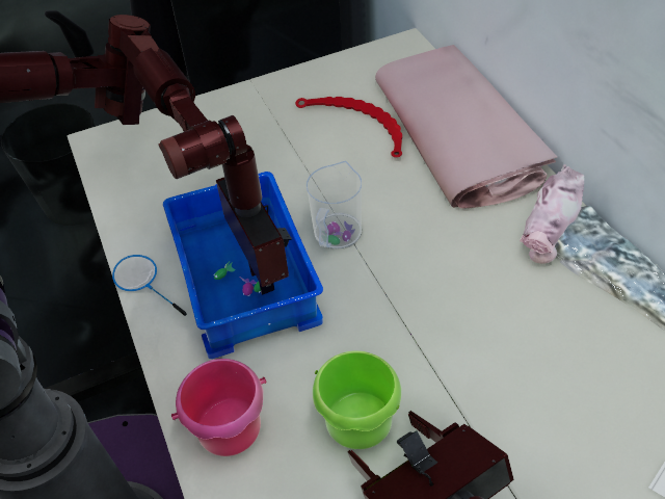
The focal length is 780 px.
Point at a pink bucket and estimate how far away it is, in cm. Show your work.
Position in the image: (220, 415)
Endpoints: (208, 451), (230, 359)
Apparent span = √((230 - 208)² + (451 - 359)²) = 95 px
True span ≈ 13.1 cm
Distance = focal length · true span / apparent span = 780 · 13.1 / 95 = 107.6 cm
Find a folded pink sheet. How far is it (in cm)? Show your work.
Position in the image: (420, 89)
Endpoints: (418, 152), (505, 99)
Apparent span = √((505 - 418)² + (152 - 99)²) = 102 px
True span ≈ 20.8 cm
Distance = focal length · true span / apparent span = 780 · 20.8 / 102 = 159.1 cm
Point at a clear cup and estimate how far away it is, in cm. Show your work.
Position in the image: (344, 215)
Endpoints: (334, 164), (334, 248)
Apparent span = 248 - 164 = 84 px
True span ≈ 14.5 cm
Distance = focal length · true span / apparent span = 780 · 14.5 / 84 = 134.6 cm
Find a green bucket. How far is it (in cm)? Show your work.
Position in the image: (342, 383)
Endpoints: (336, 354), (382, 439)
Apparent span = √((382 - 336)² + (439 - 354)²) = 97 px
True span ≈ 13.5 cm
Distance = focal length · true span / apparent span = 780 · 13.5 / 97 = 108.6 cm
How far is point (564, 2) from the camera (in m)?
1.25
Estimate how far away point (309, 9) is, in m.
2.20
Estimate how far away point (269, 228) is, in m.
1.10
